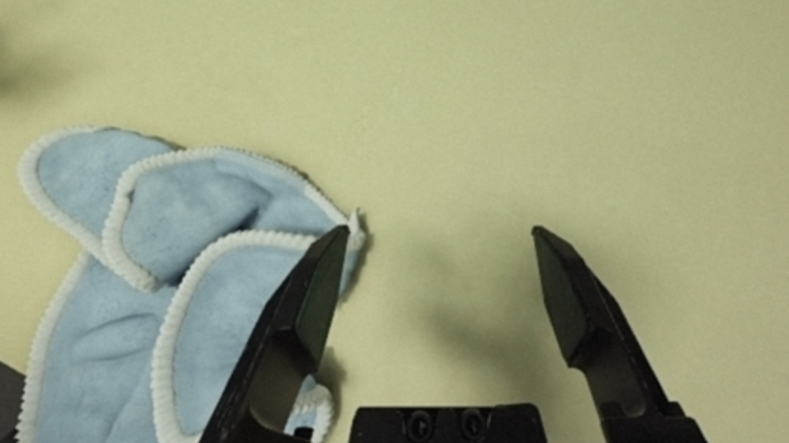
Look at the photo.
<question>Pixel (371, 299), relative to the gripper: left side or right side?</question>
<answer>Should be left.</answer>
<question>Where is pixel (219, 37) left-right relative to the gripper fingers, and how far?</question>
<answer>It's 19.9 cm to the left.</answer>
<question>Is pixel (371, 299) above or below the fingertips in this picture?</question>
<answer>Pixel (371, 299) appears below the fingertips in the picture.</answer>
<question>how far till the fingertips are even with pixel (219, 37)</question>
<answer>I'd say 20.1 cm.</answer>
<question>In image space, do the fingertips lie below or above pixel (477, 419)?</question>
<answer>In the 2D image, the fingertips are above pixel (477, 419).</answer>
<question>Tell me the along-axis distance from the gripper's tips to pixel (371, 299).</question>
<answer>Estimated 1.6 cm.</answer>
